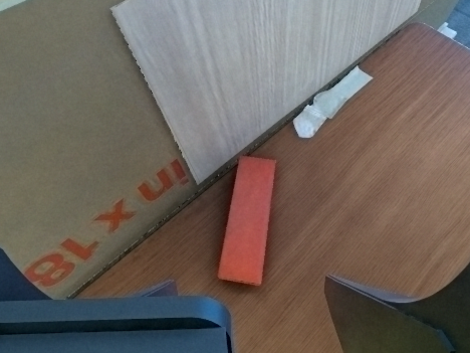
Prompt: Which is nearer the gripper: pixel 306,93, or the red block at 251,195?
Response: The red block

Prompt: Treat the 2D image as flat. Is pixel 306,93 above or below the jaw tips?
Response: Above

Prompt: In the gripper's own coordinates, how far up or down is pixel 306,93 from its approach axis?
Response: Up by 5.7 centimeters

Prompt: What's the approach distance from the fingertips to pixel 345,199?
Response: Approx. 8.1 centimeters

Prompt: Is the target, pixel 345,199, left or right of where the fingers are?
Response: Right

